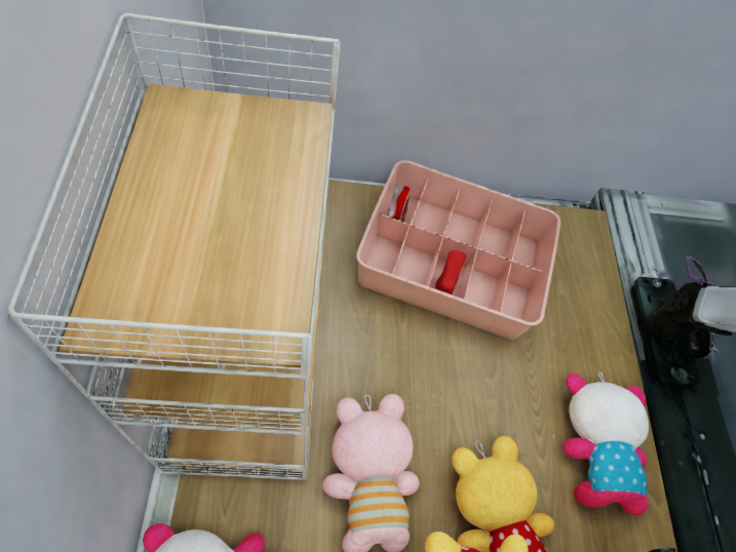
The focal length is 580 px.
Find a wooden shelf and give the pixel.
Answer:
[211, 306]

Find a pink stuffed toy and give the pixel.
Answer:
[377, 500]

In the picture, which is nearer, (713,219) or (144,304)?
(144,304)

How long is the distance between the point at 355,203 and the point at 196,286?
2.023ft

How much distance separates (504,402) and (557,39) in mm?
556

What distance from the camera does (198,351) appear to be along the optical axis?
44.1 centimetres

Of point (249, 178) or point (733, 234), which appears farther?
point (733, 234)

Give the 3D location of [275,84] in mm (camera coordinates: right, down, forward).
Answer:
(-151, -312, 939)

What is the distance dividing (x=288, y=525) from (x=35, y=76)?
61.7 centimetres

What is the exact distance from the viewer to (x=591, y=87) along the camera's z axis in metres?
0.928

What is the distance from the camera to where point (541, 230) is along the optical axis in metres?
1.032

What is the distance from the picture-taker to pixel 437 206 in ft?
3.519

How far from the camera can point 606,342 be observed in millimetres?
974

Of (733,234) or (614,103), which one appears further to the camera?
(733,234)

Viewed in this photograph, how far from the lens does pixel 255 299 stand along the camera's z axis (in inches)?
18.43

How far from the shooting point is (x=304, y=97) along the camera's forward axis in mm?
962

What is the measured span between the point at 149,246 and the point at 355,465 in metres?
0.421

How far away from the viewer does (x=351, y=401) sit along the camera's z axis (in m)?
0.806

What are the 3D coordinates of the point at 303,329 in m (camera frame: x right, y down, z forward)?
(-0.051, 0.043, 0.458)

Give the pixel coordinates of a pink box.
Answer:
(503, 227)
